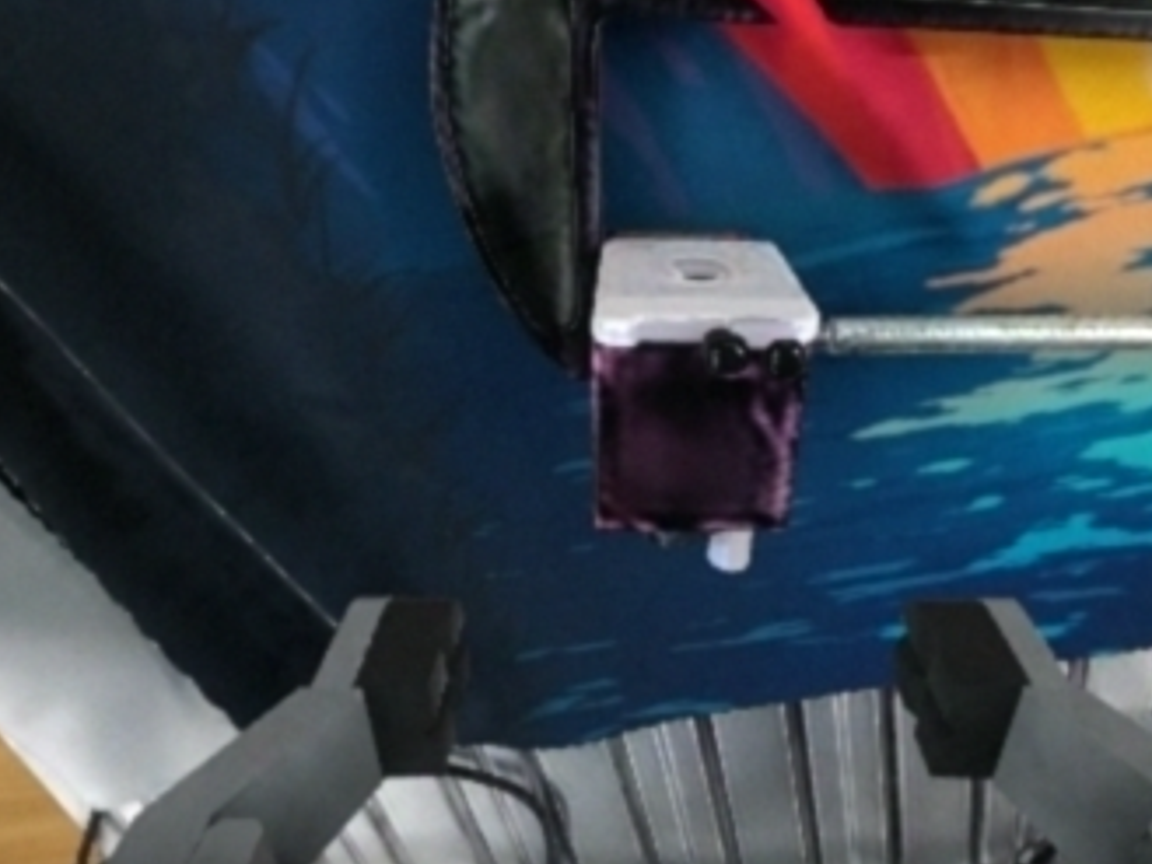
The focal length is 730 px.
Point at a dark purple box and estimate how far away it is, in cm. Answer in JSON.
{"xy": [733, 327], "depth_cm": 13.9}
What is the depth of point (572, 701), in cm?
31.1
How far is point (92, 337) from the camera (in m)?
0.214
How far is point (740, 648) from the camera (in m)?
0.300
